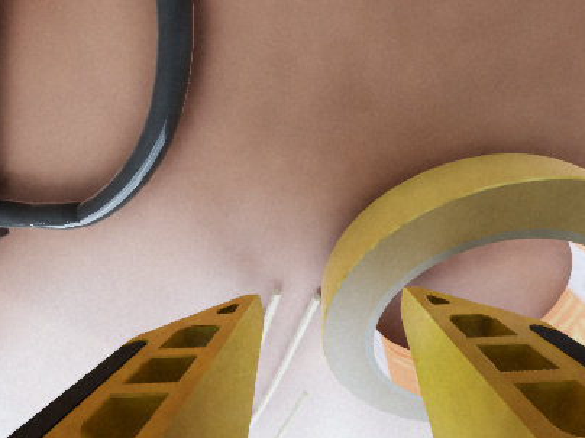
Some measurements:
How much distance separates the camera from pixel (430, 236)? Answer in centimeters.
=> 6.5 centimeters
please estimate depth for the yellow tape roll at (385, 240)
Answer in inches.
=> 2.6 inches
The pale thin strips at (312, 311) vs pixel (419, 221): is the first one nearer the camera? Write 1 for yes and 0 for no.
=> 0
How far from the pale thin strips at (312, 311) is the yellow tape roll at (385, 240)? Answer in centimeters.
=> 5.0 centimeters
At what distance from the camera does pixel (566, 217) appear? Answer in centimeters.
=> 5.9 centimeters
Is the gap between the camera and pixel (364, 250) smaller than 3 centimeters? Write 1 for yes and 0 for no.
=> 0
